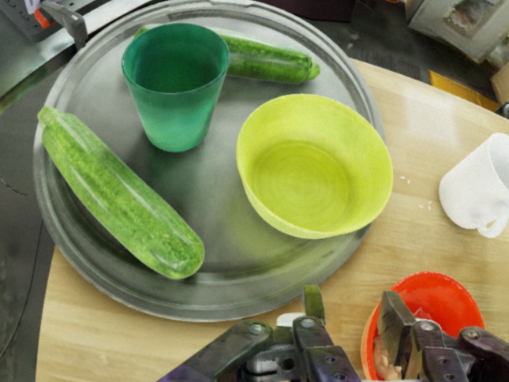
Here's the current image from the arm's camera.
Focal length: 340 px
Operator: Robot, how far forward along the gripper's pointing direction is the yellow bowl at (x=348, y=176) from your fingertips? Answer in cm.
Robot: Looks like 14.8 cm.
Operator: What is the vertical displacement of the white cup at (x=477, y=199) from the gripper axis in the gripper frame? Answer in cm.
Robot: 3.7 cm up in the tool frame.
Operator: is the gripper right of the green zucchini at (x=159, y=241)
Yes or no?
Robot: Yes
